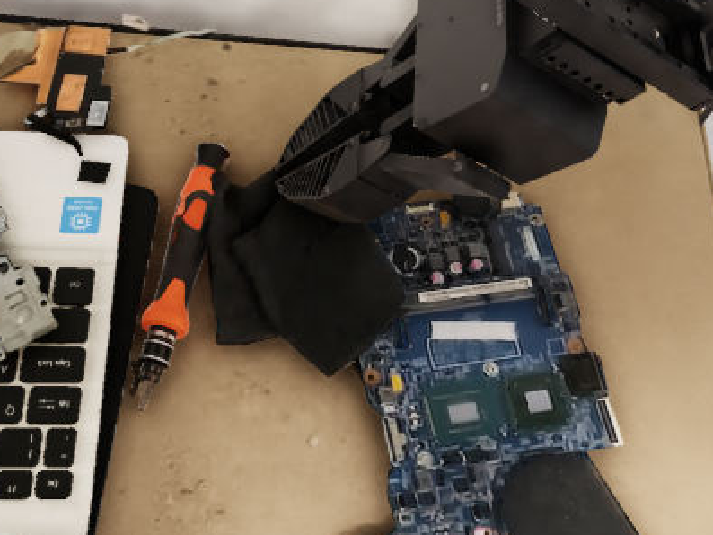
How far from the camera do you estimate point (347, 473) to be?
1.413 feet

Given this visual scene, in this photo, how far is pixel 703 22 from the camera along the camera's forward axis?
370mm

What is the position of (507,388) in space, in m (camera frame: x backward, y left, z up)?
(-0.441, -0.065, -0.052)

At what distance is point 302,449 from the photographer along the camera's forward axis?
433mm

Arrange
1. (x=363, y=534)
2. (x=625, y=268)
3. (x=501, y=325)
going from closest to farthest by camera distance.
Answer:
(x=363, y=534) < (x=501, y=325) < (x=625, y=268)

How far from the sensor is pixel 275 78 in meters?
0.52

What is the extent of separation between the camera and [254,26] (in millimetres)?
546

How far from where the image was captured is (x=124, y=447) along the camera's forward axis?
1.396 ft

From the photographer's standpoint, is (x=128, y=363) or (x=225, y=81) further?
(x=225, y=81)

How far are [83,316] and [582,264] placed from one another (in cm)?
23.3

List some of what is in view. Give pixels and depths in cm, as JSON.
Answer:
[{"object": "heatsink plate", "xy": [72, 85], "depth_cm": 49.2}, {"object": "orange black screwdriver", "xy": [187, 239], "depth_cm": 45.0}, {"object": "blue motherboard", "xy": [487, 392], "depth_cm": 43.8}]

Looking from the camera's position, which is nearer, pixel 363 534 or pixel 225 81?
pixel 363 534

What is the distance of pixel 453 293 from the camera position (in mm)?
455

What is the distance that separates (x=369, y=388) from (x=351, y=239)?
68 millimetres

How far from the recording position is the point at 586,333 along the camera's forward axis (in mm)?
471

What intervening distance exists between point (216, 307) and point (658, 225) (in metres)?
0.22

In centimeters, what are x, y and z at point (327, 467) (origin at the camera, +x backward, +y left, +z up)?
(-43.1, 1.2, -8.4)

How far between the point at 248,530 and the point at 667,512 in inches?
7.00
